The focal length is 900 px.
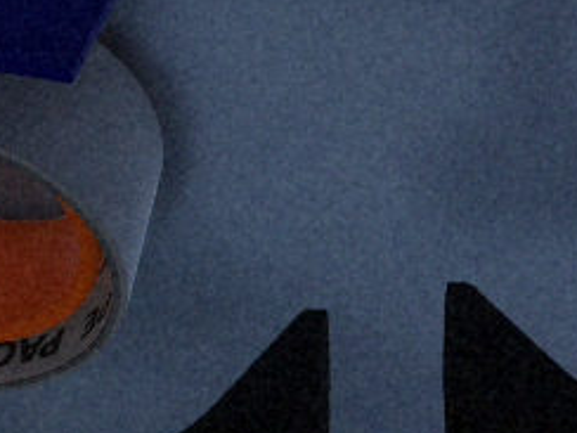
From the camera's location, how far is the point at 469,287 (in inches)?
4.01

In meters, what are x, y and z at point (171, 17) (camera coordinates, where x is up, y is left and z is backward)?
(0.046, 0.027, -0.210)

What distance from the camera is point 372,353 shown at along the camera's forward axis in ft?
0.924

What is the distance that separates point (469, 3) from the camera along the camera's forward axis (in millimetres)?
200

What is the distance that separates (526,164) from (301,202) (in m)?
0.060

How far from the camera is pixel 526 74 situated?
8.31 inches

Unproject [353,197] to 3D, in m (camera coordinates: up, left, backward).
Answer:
(0.005, -0.017, -0.241)

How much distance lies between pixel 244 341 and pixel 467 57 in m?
0.118

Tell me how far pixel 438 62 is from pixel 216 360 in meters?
0.126

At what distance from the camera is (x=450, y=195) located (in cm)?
23.8

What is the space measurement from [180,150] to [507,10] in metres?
0.090

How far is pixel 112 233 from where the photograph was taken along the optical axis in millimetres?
190

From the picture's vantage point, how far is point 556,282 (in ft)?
0.839

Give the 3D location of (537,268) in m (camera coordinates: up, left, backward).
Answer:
(-0.015, -0.071, -0.253)

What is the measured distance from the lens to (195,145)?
234 millimetres

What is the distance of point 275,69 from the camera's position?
0.217 meters
